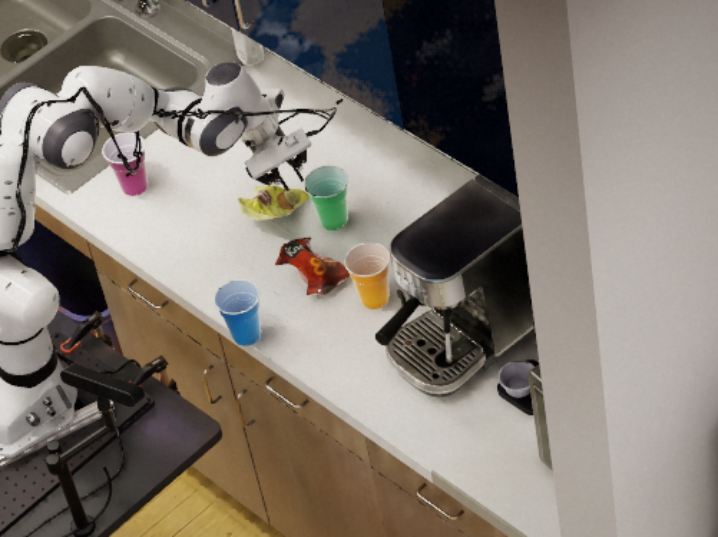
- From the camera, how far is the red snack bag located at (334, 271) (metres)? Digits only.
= 4.84
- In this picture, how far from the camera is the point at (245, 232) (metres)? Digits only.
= 5.00
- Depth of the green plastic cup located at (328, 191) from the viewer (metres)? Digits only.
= 4.97
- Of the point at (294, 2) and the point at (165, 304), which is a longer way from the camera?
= point at (165, 304)
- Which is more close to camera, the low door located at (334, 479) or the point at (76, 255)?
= low door located at (334, 479)
